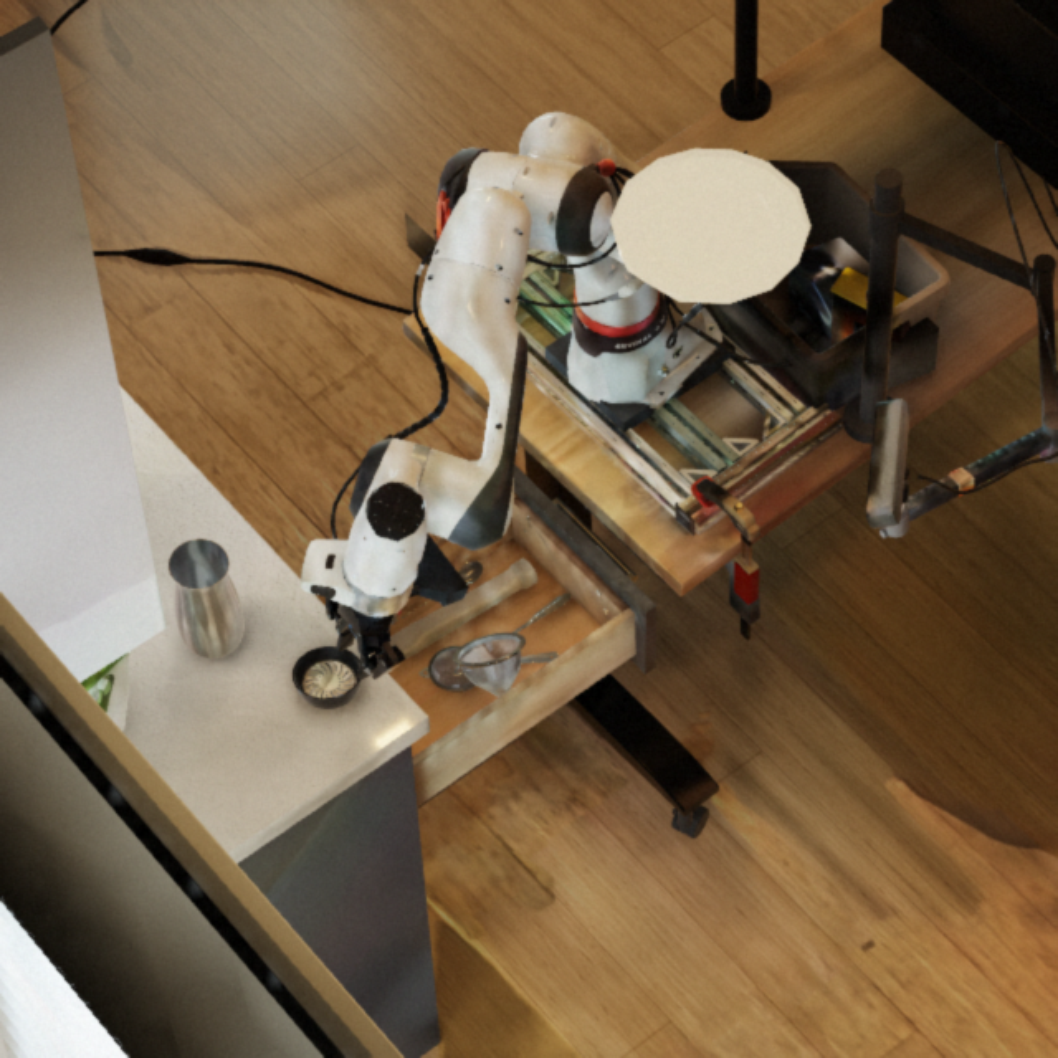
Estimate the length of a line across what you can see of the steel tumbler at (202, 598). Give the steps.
True size: about 8.0 cm
Opposite edges: (173, 603), (237, 594)
Apparent size = sqrt((237 - 173)^2 + (603 - 594)^2) = 65 px
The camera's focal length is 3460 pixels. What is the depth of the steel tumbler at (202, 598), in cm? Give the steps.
Depth = focal length * true size / apparent size = 3460 * 8.0 / 65 = 425.8 cm
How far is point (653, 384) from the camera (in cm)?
475.1
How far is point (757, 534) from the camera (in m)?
4.621
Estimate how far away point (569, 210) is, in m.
4.140
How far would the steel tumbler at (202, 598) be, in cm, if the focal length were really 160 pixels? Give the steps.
Depth = focal length * true size / apparent size = 160 * 8.0 / 65 = 19.7 cm
